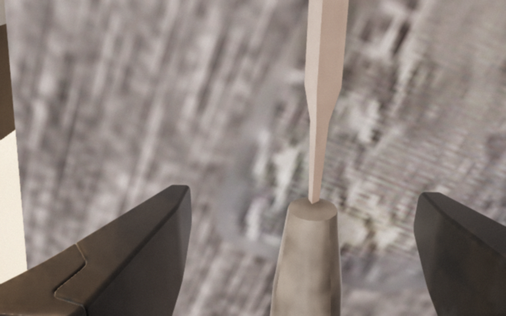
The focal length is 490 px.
(1) What would it take, sideways and vertically, for the arm to point at the point at (x=325, y=133)?
Solution: Right: 0.5 cm; up: 1.6 cm
(2) How far ahead of the fingertips, in the direction they point, is the point at (x=325, y=133)?
Solution: 0.8 cm
(3) What is the projected distance from the fingertips to the point at (x=329, y=72) along the approach direction?
Solution: 0.6 cm
